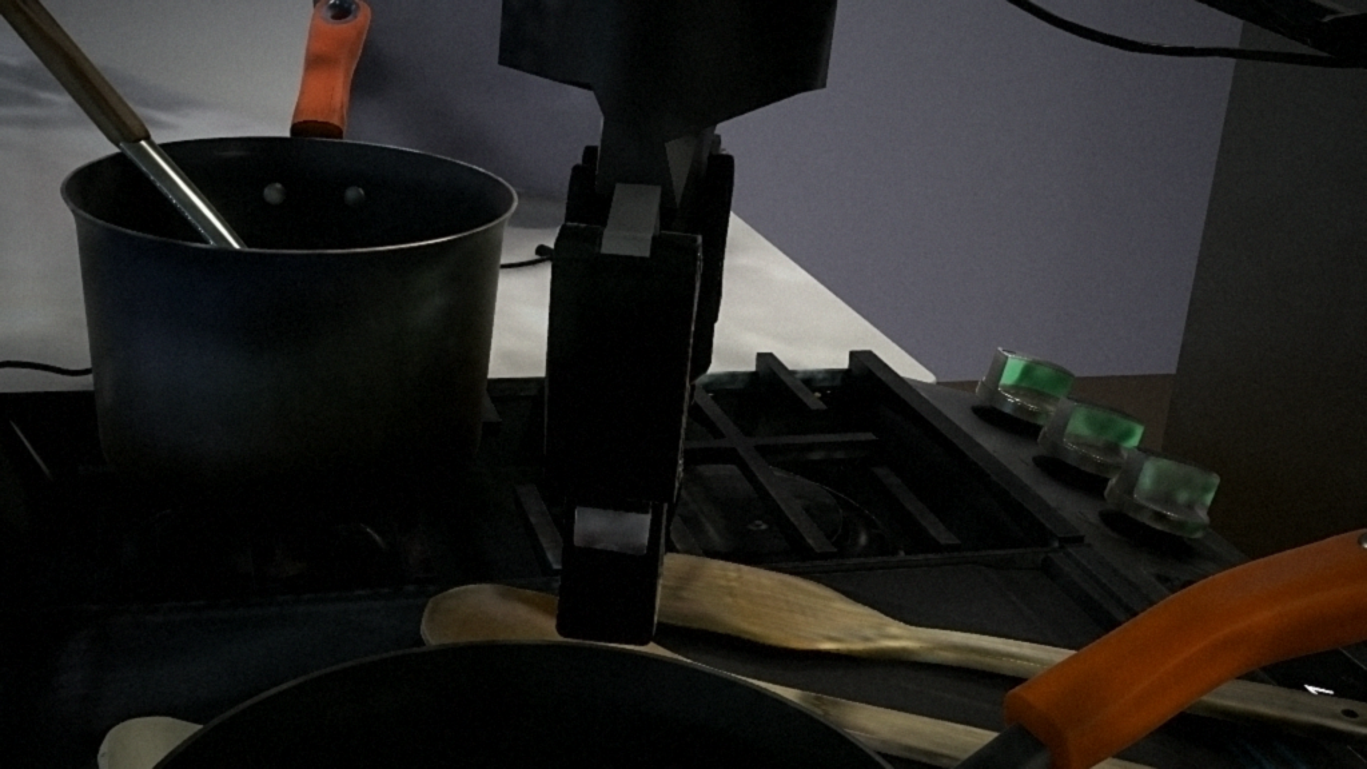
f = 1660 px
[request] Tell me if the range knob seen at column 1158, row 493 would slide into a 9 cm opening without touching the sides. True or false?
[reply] True.
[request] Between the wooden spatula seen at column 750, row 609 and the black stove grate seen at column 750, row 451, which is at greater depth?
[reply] The black stove grate.
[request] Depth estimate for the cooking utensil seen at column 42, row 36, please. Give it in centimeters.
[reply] ~75.4 cm.
